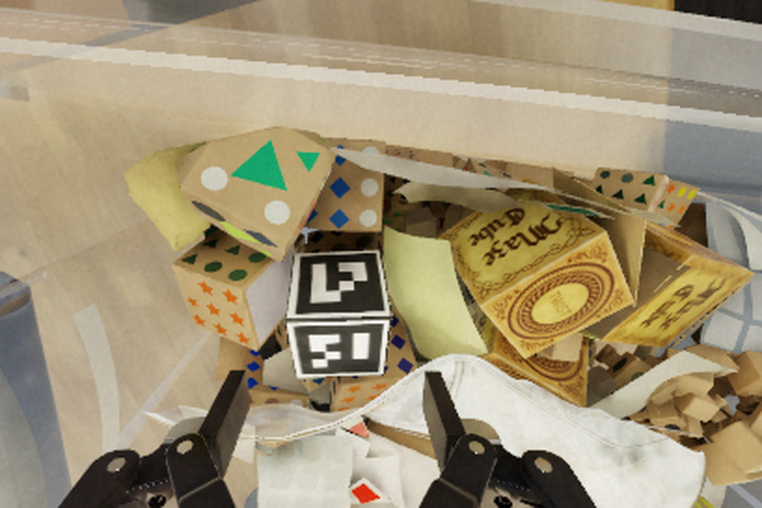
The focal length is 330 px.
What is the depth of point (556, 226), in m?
0.152
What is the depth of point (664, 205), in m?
0.199
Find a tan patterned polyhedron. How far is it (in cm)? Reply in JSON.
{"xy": [233, 187], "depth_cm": 15.8}
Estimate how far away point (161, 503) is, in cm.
10.5
